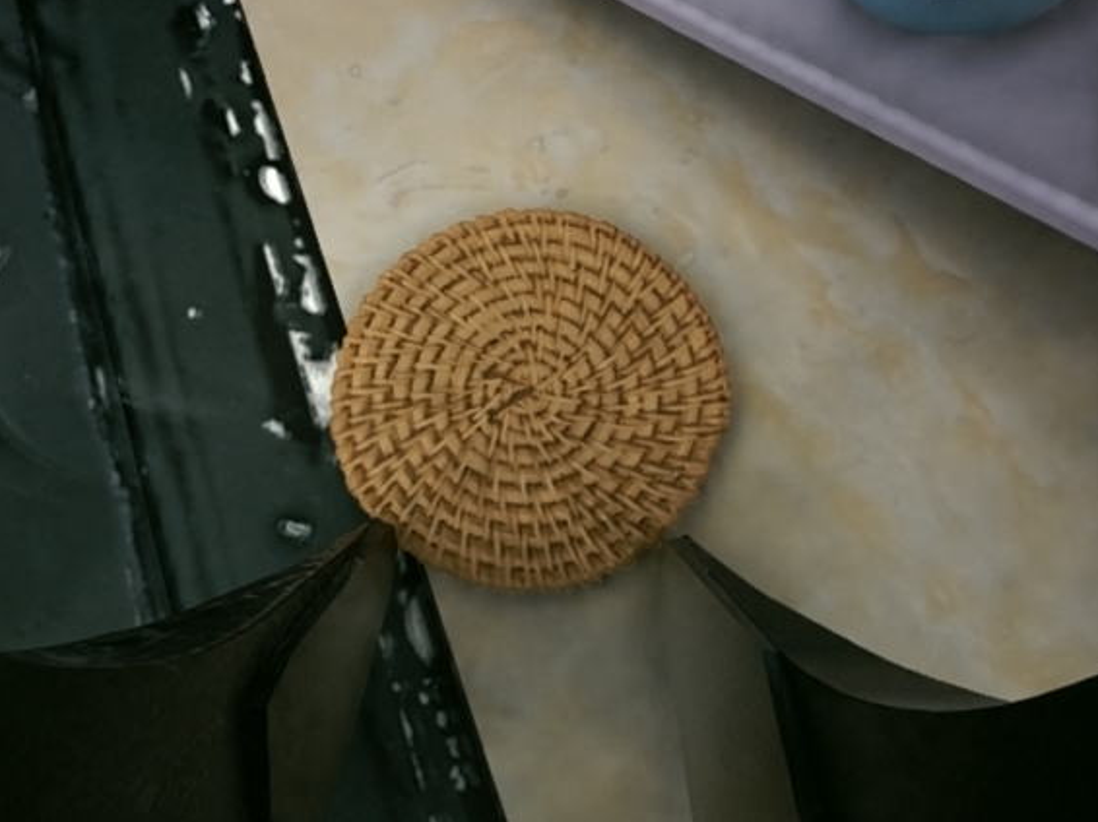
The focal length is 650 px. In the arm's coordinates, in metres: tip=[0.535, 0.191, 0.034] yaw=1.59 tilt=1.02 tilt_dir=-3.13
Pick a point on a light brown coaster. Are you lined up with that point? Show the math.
Light brown coaster: at (528, 466)
Going straight down, the gripper lands at: (522, 522)
Gap right in the image ≈ 0.000 m
Gap up in the image ≈ 0.014 m
Image right, in the arm's axes = (cos(yaw), sin(yaw)) = (cos(1.59), sin(1.59)) = (-0.019, 1.000)
Image up, in the arm's axes = (-sin(yaw), cos(yaw)) = (-1.000, -0.019)
Move = gap right × image right + gap up × image up = 0.000 × (-0.019, 1.000) + 0.014 × (-1.000, -0.019) = (-0.014, 0.000) m
New position = tip + move = (0.535, 0.191) + (-0.014, 0.000) = (0.521, 0.191) m
Distance to move = √((-0.014)² + 0.000²) = 0.014 m
Lined up (within 0.02 m)? 0.014 < 0.02, so yes
